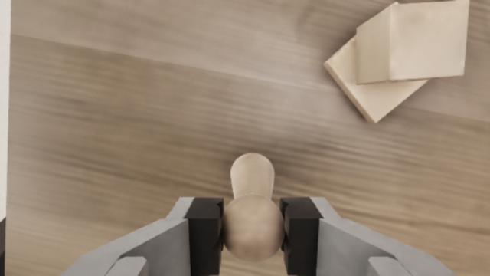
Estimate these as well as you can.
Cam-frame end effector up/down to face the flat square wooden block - up
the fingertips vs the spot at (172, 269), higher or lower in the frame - higher
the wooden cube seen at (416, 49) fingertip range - 9 centimetres
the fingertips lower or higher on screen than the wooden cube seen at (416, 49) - lower
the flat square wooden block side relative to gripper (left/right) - right
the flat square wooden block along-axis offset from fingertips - 5 centimetres
